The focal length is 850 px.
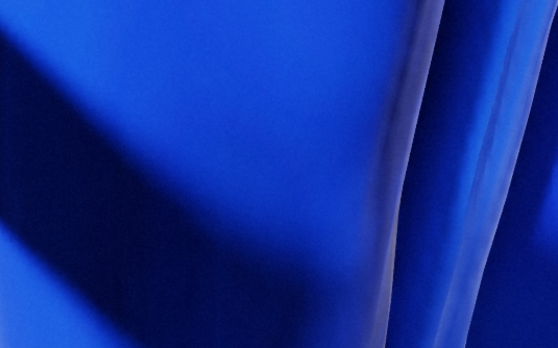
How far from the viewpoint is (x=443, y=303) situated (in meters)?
0.145

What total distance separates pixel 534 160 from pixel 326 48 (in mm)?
104

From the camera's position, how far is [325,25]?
8.5cm

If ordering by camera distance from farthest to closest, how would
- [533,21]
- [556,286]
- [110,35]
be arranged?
[556,286]
[533,21]
[110,35]

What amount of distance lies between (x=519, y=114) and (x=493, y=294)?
0.069m

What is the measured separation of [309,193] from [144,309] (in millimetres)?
24

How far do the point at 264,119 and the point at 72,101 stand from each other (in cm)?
2.0

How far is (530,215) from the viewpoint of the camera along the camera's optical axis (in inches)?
7.24

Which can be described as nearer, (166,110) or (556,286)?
(166,110)

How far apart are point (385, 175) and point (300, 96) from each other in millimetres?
20

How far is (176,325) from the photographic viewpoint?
0.325 feet

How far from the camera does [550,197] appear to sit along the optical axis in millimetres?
181

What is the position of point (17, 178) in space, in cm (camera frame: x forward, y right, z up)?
(9.7, -3.0, -0.1)

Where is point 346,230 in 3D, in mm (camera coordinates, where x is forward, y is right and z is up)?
(99, 8, -7)

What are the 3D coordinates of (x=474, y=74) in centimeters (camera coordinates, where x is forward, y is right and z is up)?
(12.2, 2.8, 1.4)

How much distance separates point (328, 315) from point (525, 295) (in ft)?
0.334

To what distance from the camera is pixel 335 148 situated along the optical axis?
0.092 meters

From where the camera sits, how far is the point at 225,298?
0.098 meters

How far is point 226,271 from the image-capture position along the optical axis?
0.096 m

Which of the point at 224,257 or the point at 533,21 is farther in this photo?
the point at 533,21

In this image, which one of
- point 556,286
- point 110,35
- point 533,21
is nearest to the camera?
point 110,35

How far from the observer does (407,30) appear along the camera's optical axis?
0.091 meters
